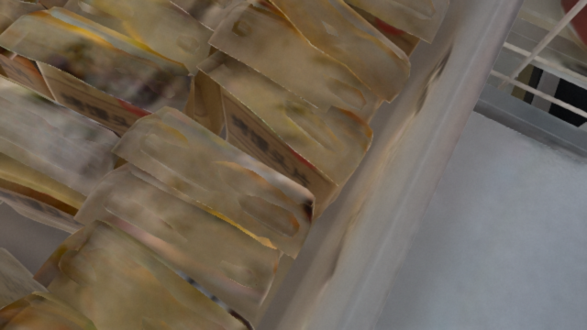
The camera sees the point at column 191, row 13 at a depth of 6 inches.
The camera sees the point at column 252, row 115 at a depth of 6 inches.
The camera sees the point at column 6, row 125 at a depth of 5 inches.
The camera sees the point at column 42, row 301 at a depth of 4 inches.
The camera sees the point at column 15, row 321 at a depth of 4 inches.
The camera sees the point at column 423, row 97 at a depth of 6 inches.
The depth at the point at column 187, row 138 is 5 inches.
The straight-line distance between the point at column 191, row 13 and the point at column 15, row 321 is 4 inches.
